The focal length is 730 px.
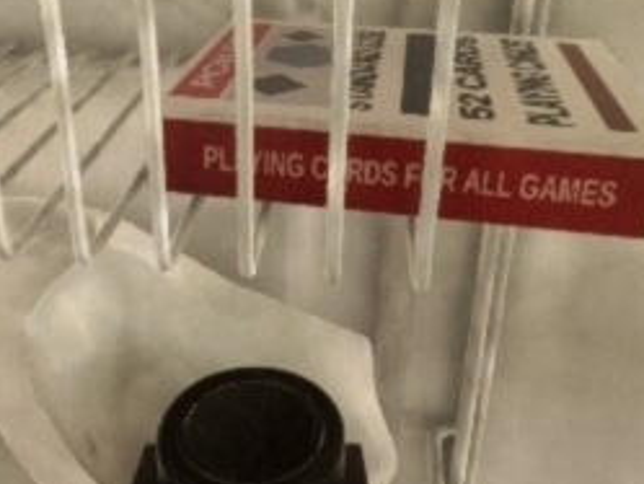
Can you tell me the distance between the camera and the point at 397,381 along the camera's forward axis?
0.274 m

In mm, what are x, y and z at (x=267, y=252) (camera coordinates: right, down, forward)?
(-19, 2, 251)

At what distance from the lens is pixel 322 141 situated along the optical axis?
0.122 m

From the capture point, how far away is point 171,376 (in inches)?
8.49

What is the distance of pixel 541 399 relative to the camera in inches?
10.59

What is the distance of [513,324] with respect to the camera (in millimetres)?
254

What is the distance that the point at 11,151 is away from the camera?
0.782 ft

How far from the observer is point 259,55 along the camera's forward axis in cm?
15.0

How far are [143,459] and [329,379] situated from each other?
67mm

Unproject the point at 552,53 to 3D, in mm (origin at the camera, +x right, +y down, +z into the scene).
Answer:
(50, -42, 159)

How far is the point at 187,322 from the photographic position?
0.726ft

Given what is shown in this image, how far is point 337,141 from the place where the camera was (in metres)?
0.098

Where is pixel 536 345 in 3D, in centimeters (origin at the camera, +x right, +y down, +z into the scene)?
(7.2, 3.3, 25.7)

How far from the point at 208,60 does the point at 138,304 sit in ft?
0.302
